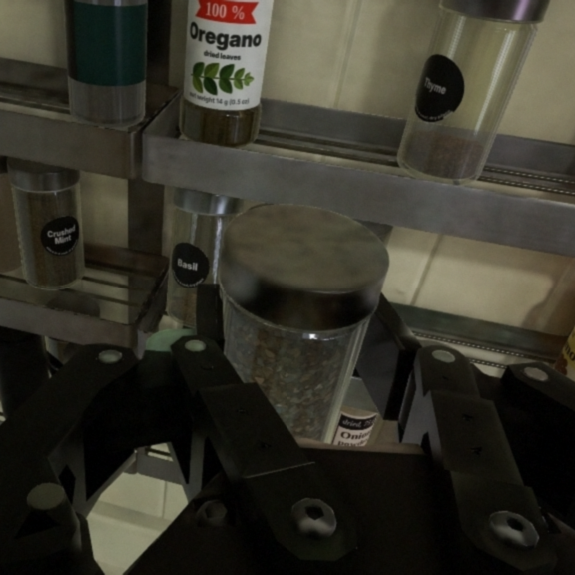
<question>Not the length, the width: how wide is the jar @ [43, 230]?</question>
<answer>About 4.2 centimetres across.</answer>
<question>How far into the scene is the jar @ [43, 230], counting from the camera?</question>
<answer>Somewhere near 35.5 centimetres.</answer>
